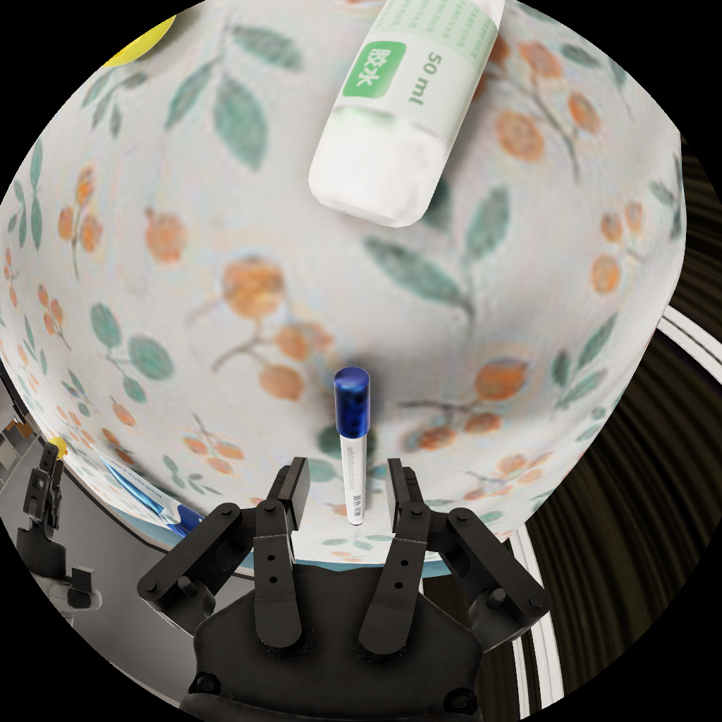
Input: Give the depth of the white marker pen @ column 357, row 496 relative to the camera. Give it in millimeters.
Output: Looks like 159 mm.
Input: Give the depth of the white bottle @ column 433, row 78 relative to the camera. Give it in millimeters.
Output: Looks like 41 mm.
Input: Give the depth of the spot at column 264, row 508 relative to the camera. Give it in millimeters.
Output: Looks like 95 mm.
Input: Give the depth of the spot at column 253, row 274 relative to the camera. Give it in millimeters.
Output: Looks like 100 mm.
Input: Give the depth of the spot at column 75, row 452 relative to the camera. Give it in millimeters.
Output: Looks like 212 mm.
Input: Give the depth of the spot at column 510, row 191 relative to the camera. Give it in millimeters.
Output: Looks like 79 mm.
